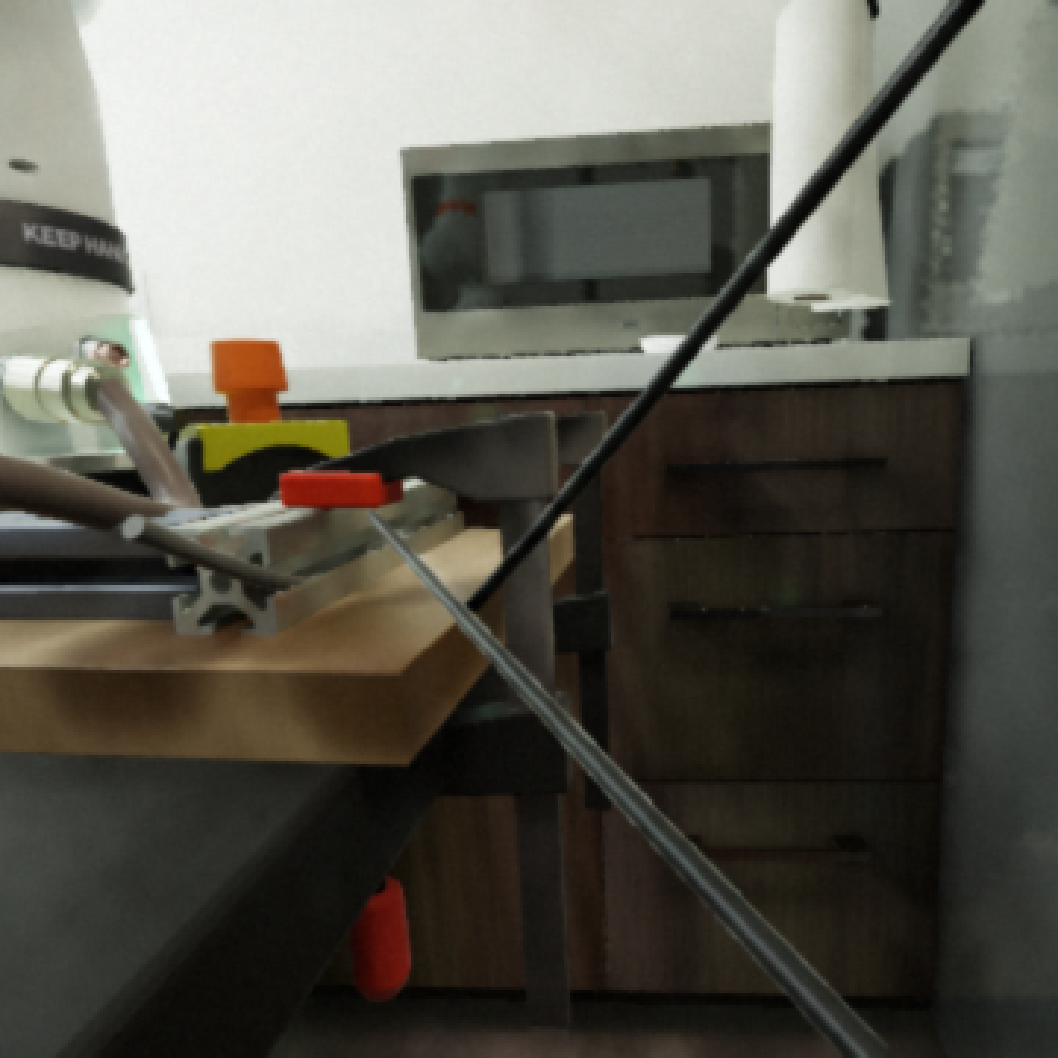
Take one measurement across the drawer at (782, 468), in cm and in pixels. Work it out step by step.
Real size ≈ 15.0 cm
Endpoints: (780, 390), (785, 531)
Apparent size = √((785 - 780)² + (531 - 390)²) = 141 px
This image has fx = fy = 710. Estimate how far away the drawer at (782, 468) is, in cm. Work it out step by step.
Distance from the camera = focal length × real size / apparent size = 710 × 15.0 / 141 = 75.5 cm
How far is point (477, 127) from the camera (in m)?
1.285
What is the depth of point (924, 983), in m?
0.852
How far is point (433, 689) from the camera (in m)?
0.230
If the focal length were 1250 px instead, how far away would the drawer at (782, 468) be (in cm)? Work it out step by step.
Distance from the camera = focal length × real size / apparent size = 1250 × 15.0 / 141 = 133.0 cm
